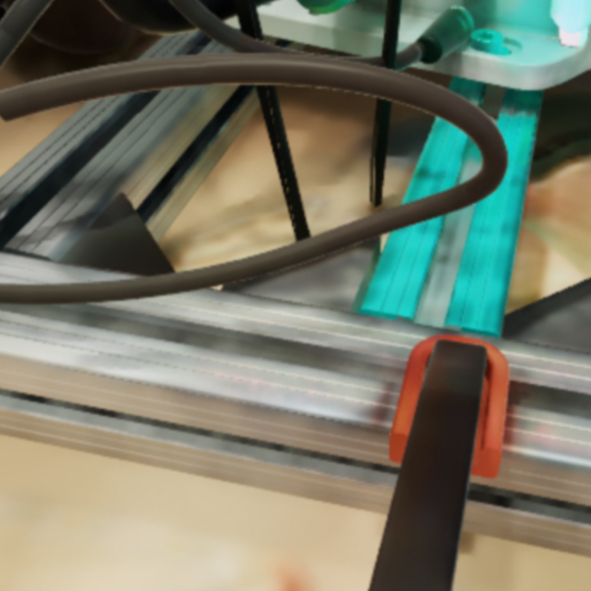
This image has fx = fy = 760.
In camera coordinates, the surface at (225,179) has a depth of 32.6 centimetres.
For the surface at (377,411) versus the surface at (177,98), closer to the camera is the surface at (377,411).
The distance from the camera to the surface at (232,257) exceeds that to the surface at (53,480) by 7.1 centimetres.
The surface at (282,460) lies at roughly 19.6 centimetres from the camera.
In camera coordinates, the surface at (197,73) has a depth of 13.4 centimetres.
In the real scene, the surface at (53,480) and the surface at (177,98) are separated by 15.7 centimetres, point to point.
